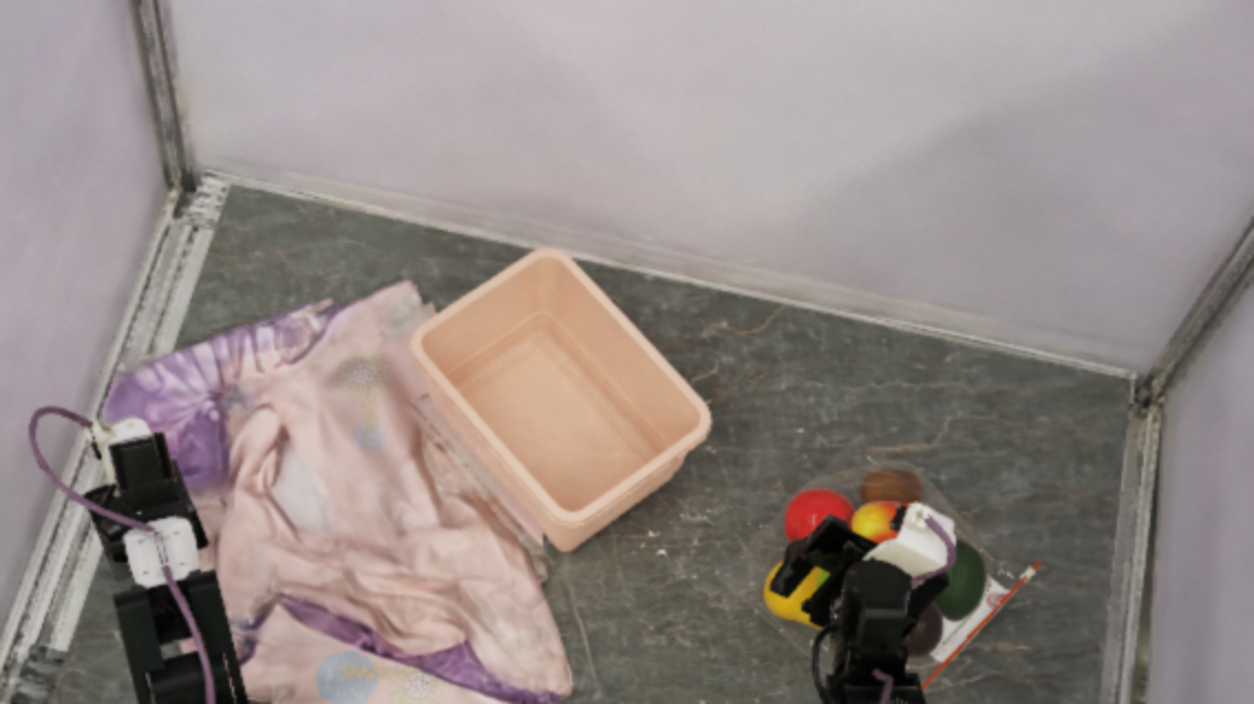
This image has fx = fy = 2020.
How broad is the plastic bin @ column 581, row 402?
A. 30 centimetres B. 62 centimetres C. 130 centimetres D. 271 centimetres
A
